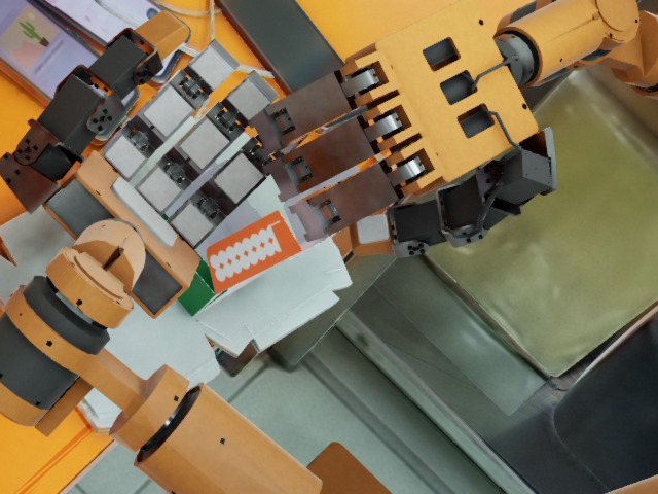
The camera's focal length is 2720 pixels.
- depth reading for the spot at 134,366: 211 centimeters
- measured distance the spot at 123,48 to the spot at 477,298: 146 centimeters
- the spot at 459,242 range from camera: 210 centimeters
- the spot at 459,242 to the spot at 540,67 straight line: 15 centimeters
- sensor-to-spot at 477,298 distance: 339 centimeters
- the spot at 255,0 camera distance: 241 centimeters
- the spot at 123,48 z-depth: 199 centimeters
